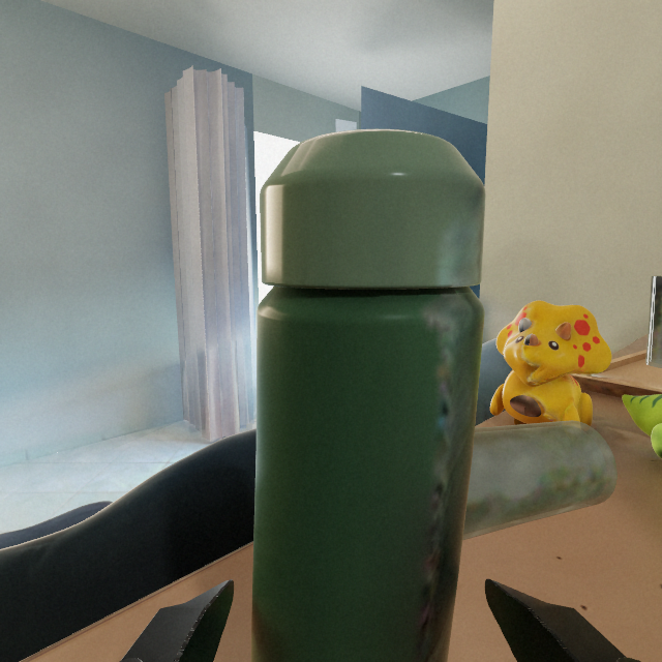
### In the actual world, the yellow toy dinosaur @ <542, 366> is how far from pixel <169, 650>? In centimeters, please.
~38.0 cm

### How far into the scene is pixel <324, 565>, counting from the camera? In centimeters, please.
~11.2 cm

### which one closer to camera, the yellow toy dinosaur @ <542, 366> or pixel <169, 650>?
Pixel <169, 650>

